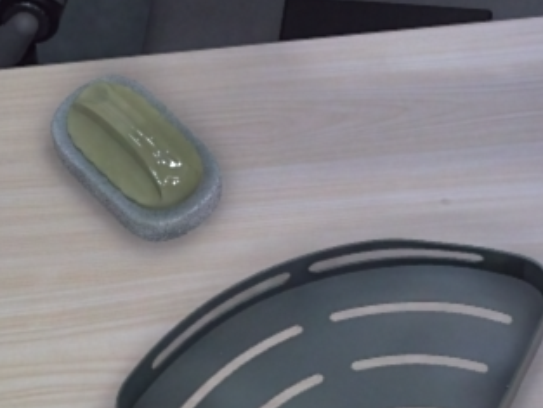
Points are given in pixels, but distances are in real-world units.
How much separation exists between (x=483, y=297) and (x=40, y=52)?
3.364 feet

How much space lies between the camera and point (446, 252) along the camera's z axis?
1.56 m

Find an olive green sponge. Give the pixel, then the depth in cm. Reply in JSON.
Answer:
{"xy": [106, 160], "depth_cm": 157.7}

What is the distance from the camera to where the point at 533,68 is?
1.64 metres

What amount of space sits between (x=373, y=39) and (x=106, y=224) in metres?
0.24

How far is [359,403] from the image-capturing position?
4.913 feet

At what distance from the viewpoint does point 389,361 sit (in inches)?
59.65

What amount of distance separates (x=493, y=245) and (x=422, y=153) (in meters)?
0.09

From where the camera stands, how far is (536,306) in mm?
1531

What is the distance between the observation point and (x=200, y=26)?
2.20 metres

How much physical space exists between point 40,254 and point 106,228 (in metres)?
0.05

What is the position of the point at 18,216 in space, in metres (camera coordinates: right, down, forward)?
(-0.177, 0.009, 1.590)

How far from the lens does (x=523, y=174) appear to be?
1589 millimetres

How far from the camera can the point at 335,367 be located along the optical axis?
59.56 inches

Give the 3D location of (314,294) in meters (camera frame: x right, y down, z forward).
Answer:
(0.029, 0.061, 1.543)
